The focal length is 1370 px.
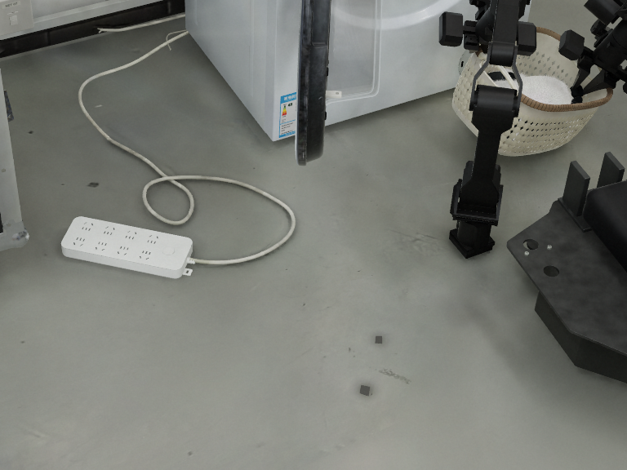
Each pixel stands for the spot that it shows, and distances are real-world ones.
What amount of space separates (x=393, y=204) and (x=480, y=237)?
0.21m

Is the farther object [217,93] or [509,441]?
[217,93]

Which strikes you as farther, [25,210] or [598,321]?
[25,210]

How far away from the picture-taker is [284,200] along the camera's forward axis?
2.67 metres

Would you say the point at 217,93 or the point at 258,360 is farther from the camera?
the point at 217,93

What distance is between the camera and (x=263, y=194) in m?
2.67

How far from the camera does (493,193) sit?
2.48 m

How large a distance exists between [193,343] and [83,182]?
478 millimetres

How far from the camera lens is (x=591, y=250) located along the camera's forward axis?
2370 mm

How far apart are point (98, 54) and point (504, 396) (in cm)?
122.8

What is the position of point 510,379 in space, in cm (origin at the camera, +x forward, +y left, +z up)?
(236.0, -33.9, -24.8)

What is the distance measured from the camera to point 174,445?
2227mm

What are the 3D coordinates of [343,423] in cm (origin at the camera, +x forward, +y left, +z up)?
(227.5, -4.9, -31.2)

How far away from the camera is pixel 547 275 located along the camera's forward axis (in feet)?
7.75

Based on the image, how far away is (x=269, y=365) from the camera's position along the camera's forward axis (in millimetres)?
2359

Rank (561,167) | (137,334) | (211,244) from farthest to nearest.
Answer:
(561,167)
(211,244)
(137,334)

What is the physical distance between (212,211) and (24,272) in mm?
377

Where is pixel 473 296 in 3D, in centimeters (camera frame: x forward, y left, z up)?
(250.0, -29.2, -11.2)

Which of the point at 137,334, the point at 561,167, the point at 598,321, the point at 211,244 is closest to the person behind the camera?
the point at 598,321

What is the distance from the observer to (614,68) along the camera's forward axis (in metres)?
2.68

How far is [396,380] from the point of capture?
7.699 ft

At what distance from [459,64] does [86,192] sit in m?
0.81

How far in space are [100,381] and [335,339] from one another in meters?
0.41
